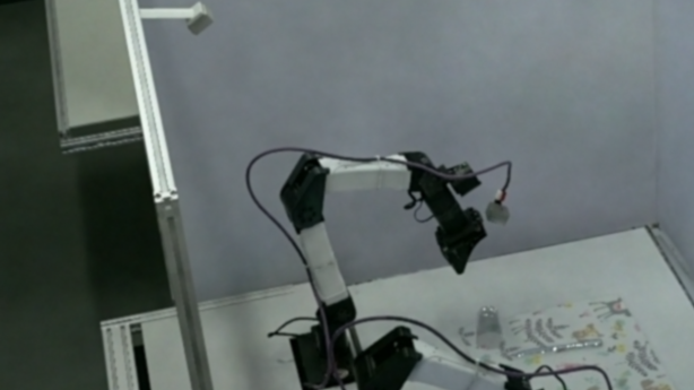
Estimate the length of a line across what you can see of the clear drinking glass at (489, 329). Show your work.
True size ≈ 8.8 cm
Edge pixels: (489, 306), (489, 349)
Apparent size = 349 − 306 = 43 px
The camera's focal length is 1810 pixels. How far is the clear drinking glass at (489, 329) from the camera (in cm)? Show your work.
Depth = focal length × true size / apparent size = 1810 × 8.8 / 43 = 370.4 cm
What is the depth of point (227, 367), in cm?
376.3
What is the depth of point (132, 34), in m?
2.888
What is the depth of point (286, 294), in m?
3.977
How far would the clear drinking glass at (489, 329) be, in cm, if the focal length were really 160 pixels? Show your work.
Depth = focal length × true size / apparent size = 160 × 8.8 / 43 = 32.7 cm
